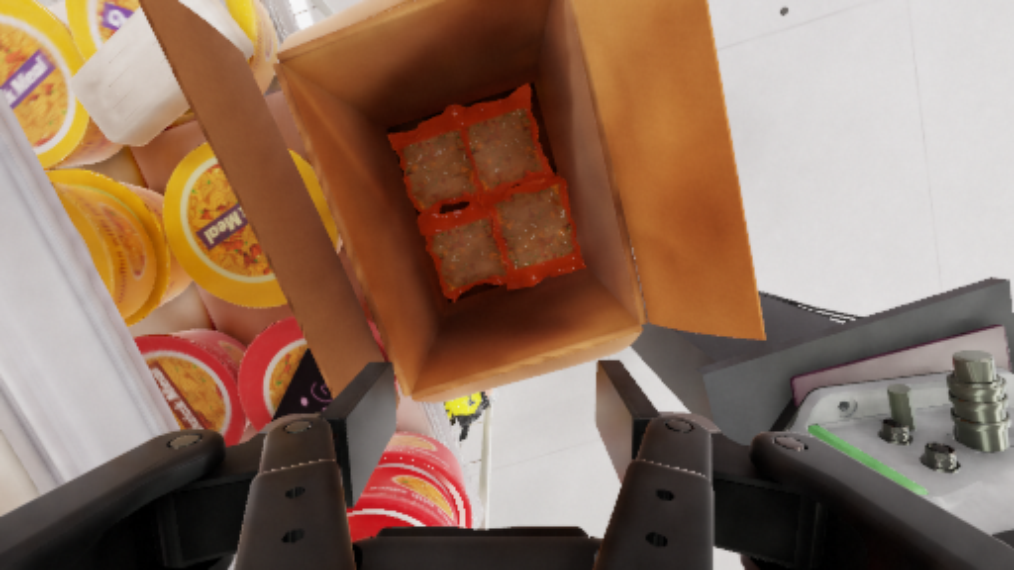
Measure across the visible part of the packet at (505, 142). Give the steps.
Real span ~ 11.0 cm
Opposite edges: (471, 153), (538, 132)
Span in the image = sqrt((538 - 471)**2 + (153 - 132)**2) = 70 px
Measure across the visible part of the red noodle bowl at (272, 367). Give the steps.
Real span ~ 5.1 cm
Opposite edges: (243, 358), (291, 381)
Span in the image = sqrt((291 - 243)**2 + (381 - 358)**2) = 53 px
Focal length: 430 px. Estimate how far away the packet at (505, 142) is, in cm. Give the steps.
Depth = focal length * real span / span in the image = 430 * 11.0 / 70 = 67.6 cm
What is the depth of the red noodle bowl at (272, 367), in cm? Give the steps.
Depth = focal length * real span / span in the image = 430 * 5.1 / 53 = 41.4 cm
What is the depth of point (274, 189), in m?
0.274
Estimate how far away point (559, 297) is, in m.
0.547
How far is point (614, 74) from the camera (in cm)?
31.0
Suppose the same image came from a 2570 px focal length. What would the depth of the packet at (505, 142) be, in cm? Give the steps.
Depth = focal length * real span / span in the image = 2570 * 11.0 / 70 = 403.9 cm
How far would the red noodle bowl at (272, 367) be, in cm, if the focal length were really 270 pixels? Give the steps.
Depth = focal length * real span / span in the image = 270 * 5.1 / 53 = 26.0 cm
